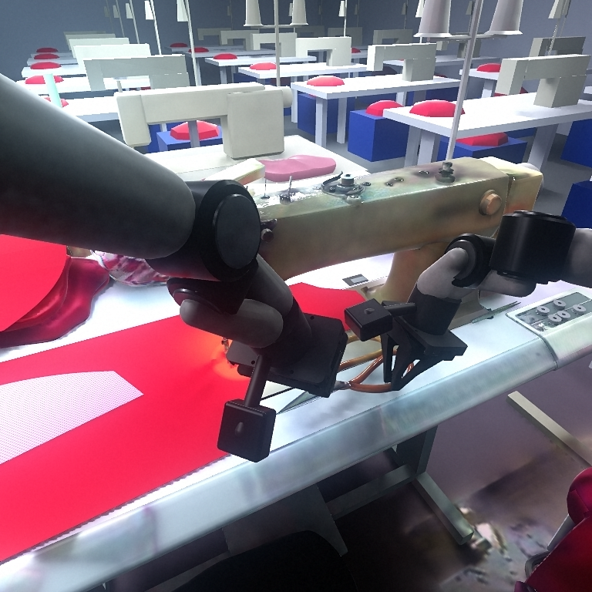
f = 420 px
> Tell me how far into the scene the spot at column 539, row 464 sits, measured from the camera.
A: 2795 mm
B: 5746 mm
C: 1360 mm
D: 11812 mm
C
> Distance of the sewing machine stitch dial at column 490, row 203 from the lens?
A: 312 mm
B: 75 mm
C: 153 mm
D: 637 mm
D
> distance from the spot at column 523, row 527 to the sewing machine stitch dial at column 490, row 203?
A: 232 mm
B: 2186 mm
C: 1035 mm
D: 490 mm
C
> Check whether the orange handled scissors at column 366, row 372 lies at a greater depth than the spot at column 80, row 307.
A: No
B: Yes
A
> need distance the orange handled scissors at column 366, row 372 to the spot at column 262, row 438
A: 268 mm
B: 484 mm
A
